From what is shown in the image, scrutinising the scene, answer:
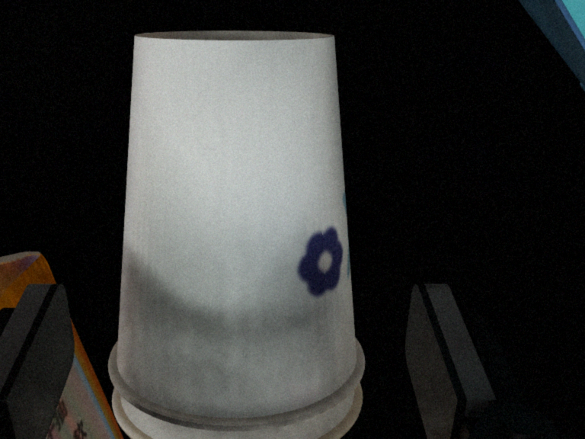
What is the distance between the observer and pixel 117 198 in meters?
0.220

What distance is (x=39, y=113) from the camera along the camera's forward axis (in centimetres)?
20.9

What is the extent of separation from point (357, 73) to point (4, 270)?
12.2 cm

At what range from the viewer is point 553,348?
24.0 centimetres

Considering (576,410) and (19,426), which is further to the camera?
(576,410)

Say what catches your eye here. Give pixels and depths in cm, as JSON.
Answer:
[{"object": "white paper cup", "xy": [215, 101], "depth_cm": 15.1}]

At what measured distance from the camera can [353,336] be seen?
0.190 meters

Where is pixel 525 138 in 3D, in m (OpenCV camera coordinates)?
(0.070, -0.025, 0.210)

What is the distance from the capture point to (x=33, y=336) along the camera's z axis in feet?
0.421

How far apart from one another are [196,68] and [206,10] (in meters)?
0.053

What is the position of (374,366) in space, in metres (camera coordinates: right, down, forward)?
(0.029, 0.052, 0.244)

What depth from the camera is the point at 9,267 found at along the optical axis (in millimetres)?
207

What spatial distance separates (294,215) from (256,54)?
0.038 meters

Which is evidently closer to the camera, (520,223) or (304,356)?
(304,356)

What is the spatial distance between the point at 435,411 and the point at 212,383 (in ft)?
0.187

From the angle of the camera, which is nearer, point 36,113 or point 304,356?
point 304,356

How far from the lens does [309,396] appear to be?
0.565ft

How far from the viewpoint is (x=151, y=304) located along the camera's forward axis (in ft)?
0.548
